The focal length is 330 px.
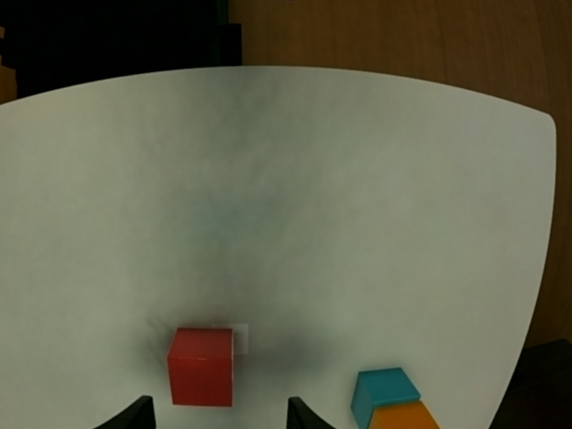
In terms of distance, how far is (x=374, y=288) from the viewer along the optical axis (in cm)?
23.0

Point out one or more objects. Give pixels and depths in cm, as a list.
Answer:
- red block (201, 385): 18.0 cm
- blue block (395, 381): 22.5 cm

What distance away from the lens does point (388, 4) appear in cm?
92.5

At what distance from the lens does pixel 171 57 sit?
2.253 ft

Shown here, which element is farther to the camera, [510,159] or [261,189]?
[510,159]

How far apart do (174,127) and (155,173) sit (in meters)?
0.032

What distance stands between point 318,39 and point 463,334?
920mm

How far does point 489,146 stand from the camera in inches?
8.96

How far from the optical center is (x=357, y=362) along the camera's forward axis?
9.39 inches

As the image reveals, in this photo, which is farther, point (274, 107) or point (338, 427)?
point (338, 427)

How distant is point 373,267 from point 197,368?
0.138 metres

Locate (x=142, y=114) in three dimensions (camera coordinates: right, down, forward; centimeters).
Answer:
(-8.9, -6.6, 19.0)

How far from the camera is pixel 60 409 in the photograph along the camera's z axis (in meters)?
0.210

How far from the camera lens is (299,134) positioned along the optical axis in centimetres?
20.7

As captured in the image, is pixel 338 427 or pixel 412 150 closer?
pixel 412 150

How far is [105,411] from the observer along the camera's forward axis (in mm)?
216

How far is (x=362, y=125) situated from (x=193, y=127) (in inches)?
4.29

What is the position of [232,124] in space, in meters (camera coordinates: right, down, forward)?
(-0.032, -0.057, 0.200)
